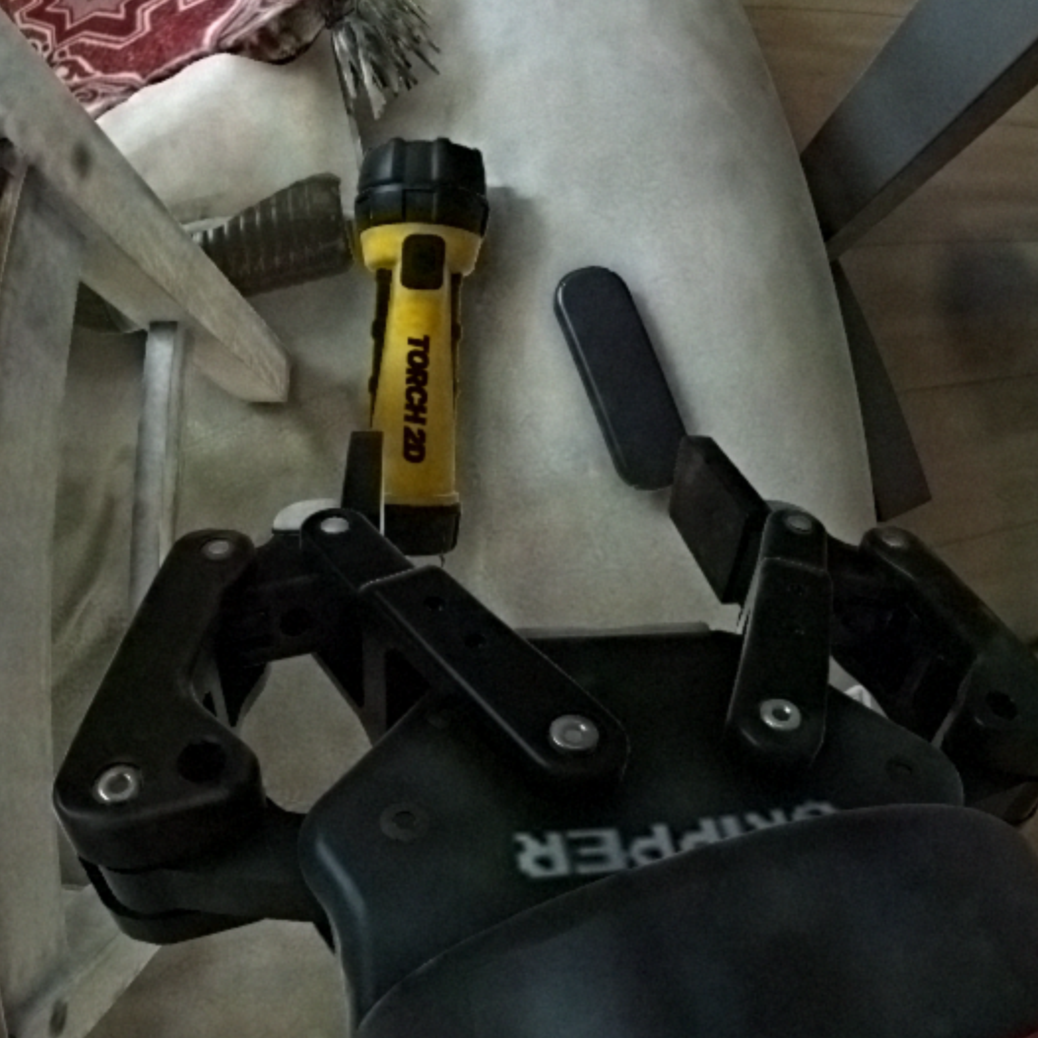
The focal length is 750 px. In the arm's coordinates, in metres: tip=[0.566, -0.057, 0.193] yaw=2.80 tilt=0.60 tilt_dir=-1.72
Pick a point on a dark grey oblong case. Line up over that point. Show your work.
Dark grey oblong case: at (611, 387)
Going straight down, the gripper lands at: (504, 508)
Error right in the picture: about 0.048 m
Error up in the picture: about 0.053 m
Picture right, in the arm's axes = (cos(yaw), sin(yaw)) = (cos(2.80), sin(2.80)) = (-0.942, 0.335)
Picture up, in the arm's axes = (-sin(yaw), cos(yaw)) = (-0.335, -0.942)
Move = error right * picture right + error up * picture up = 0.048 * (-0.942, 0.335) + 0.053 * (-0.335, -0.942) = (-0.063, -0.034) m
Goal = tip + move = (0.566, -0.057) + (-0.063, -0.034) = (0.503, -0.091) m
Length of the move = sqrt((-0.063)^2 + (-0.034)^2) = 0.072 m
Lined up before the move (within 0.02 m)? 0.072 >= 0.02, so no
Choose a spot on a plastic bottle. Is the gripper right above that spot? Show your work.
Plastic bottle: at (310, 249)
Going straight down, the gripper lands at: (504, 508)
Error right in the picture: about -0.101 m
Error up in the picture: about 0.138 m
Picture right, in the arm's axes = (cos(yaw), sin(yaw)) = (cos(2.80), sin(2.80)) = (-0.942, 0.335)
Picture up, in the arm's axes = (-sin(yaw), cos(yaw)) = (-0.335, -0.942)
Move = error right * picture right + error up * picture up = -0.101 * (-0.942, 0.335) + 0.138 * (-0.335, -0.942) = (0.049, -0.164) m
Goal = tip + move = (0.566, -0.057) + (0.049, -0.164) = (0.615, -0.221) m
Length of the move = sqrt(0.049^2 + (-0.164)^2) = 0.171 m
Lined up (within 0.02 m)? 0.171 >= 0.02, so no
